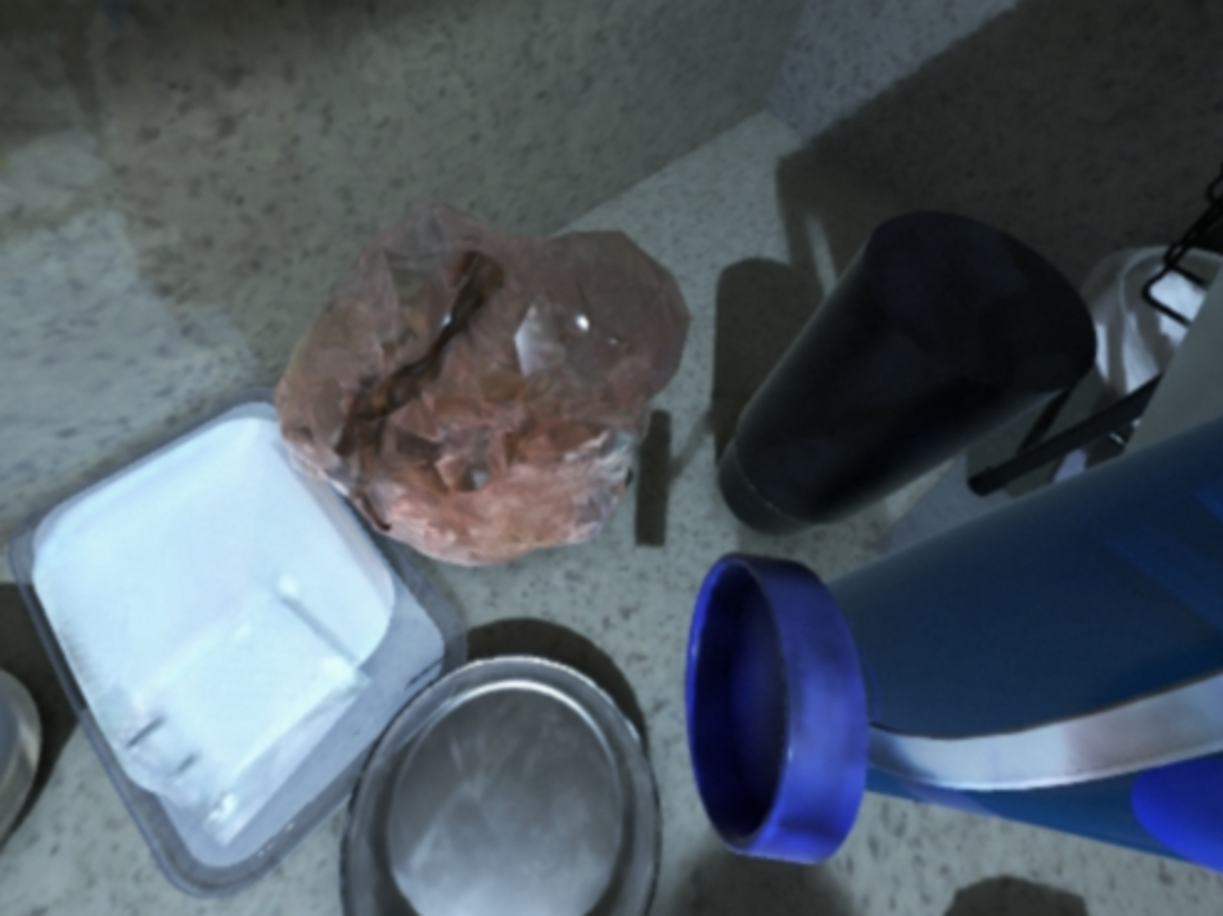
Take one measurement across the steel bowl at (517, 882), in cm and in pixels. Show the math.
True size ≈ 13.3 cm
Edges: (342, 840), (661, 840)
Size in pixels = 661 − 342 = 319 px
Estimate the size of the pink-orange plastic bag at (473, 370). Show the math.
True size ≈ 15.0 cm
Edges: (327, 304), (639, 445)
Size in pixels = √((639 − 327)² + (445 − 304)²) = 342 px
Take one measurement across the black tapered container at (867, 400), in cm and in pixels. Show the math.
True size ≈ 8.3 cm
Edges: (834, 285), (941, 463)
Size in pixels = √((941 − 834)² + (463 − 285)²) = 208 px
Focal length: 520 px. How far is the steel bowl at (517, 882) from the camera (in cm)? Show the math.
Depth = focal length × true size / size in pixels = 520 × 13.3 / 319 = 21.7 cm
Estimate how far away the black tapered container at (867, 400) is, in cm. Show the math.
Depth = focal length × true size / size in pixels = 520 × 8.3 / 208 = 20.8 cm
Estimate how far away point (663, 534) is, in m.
0.316
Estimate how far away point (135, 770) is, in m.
0.226
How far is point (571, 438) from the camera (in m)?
0.220
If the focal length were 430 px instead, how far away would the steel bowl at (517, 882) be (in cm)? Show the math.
Depth = focal length × true size / size in pixels = 430 × 13.3 / 319 = 17.9 cm
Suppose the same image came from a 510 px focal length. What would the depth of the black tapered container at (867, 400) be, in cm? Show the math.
Depth = focal length × true size / size in pixels = 510 × 8.3 / 208 = 20.4 cm
